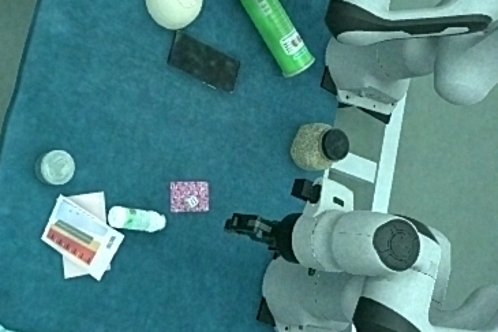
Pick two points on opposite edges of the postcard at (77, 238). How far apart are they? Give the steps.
Physical size ≈ 8.6 cm
Edge pixels: (66, 257), (93, 216)
Size in the image = √((93 − 66)² + (257 − 216)²) = 49 px
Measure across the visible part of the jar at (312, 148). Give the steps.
Physical size ≈ 9.3 cm
Edge pixels: (309, 124), (315, 170)
Size in the image = √((315 − 309)² + (170 − 124)²) = 46 px
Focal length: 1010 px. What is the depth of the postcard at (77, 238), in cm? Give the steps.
Distance = focal length × physical size ÷ size in the image = 1010 × 8.6 ÷ 49 = 177.3 cm
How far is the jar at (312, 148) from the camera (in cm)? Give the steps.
Distance = focal length × physical size ÷ size in the image = 1010 × 9.3 ÷ 46 = 204.2 cm
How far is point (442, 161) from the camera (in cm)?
332.8
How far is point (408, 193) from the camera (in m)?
3.23
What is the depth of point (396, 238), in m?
1.32
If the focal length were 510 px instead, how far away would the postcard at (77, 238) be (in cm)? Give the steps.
Distance = focal length × physical size ÷ size in the image = 510 × 8.6 ÷ 49 = 89.5 cm
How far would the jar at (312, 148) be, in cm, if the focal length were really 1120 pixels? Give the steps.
Distance = focal length × physical size ÷ size in the image = 1120 × 9.3 ÷ 46 = 226.4 cm
